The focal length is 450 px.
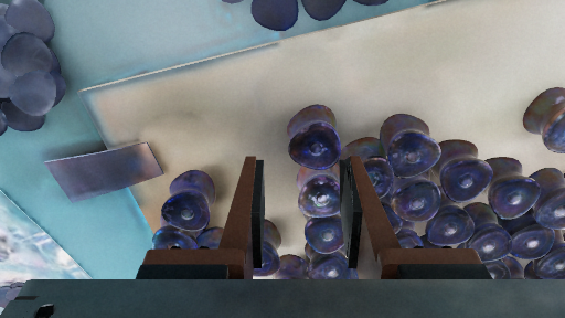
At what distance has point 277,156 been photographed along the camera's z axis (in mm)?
219

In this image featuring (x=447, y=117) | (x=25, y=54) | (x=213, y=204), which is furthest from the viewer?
(x=213, y=204)

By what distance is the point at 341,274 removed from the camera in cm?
23.0

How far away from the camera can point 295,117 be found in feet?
0.67

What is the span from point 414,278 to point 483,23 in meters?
0.12

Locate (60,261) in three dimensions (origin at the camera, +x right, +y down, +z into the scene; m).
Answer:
(-0.127, 0.058, 0.255)

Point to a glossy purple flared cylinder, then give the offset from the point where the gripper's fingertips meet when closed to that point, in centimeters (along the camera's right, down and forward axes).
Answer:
(309, 136), offset (0.3, -2.0, 0.6)

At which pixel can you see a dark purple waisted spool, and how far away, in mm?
(195, 195), 206 mm

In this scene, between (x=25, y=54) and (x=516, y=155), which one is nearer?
(x=25, y=54)

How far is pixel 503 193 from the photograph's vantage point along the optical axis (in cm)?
20.5

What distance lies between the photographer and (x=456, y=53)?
193mm

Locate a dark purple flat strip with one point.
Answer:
(76, 175)

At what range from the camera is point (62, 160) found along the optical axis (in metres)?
0.22

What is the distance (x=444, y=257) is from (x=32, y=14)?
18.4 centimetres

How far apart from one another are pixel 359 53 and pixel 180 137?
0.302 ft

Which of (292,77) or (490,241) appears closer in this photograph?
(292,77)

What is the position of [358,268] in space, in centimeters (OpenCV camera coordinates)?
(2.7, 3.9, 15.7)

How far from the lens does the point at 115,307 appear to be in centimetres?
10.2

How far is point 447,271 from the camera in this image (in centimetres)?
11.6

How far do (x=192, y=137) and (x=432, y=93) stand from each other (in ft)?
0.37
